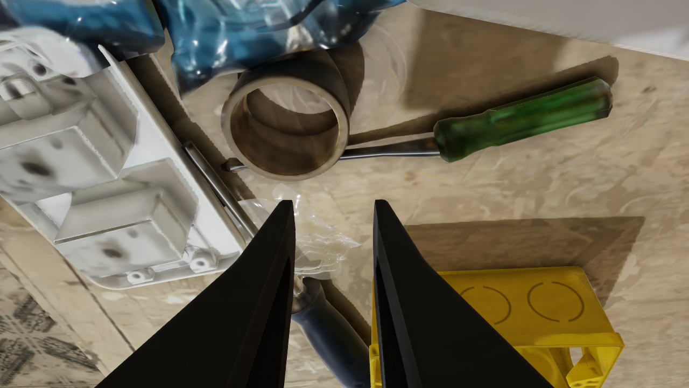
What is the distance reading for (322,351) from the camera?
26.0 centimetres

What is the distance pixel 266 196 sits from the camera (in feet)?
0.707

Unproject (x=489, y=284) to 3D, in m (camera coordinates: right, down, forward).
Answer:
(0.069, 0.043, 0.240)

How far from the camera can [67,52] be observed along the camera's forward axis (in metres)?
0.155

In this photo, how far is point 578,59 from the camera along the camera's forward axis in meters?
0.172

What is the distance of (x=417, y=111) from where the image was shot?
18.7 centimetres

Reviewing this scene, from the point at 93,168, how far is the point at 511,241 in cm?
17.7

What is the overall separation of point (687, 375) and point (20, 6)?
0.389 metres

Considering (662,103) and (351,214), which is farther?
(351,214)

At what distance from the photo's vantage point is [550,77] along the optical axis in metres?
0.177

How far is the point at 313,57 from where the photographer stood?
16.3 cm

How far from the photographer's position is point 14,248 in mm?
239

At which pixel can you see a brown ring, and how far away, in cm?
(306, 162), 18.5 cm

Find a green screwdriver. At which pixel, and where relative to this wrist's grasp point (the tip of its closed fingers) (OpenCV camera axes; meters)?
(454, 137), offset (0.042, -0.026, 0.041)

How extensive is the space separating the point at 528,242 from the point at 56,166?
0.197 metres

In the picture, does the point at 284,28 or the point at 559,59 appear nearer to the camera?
the point at 284,28

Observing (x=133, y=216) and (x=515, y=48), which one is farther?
(x=133, y=216)

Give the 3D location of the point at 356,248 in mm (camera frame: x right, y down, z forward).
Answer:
(5, 26, 237)

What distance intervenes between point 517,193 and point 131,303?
20.3 cm
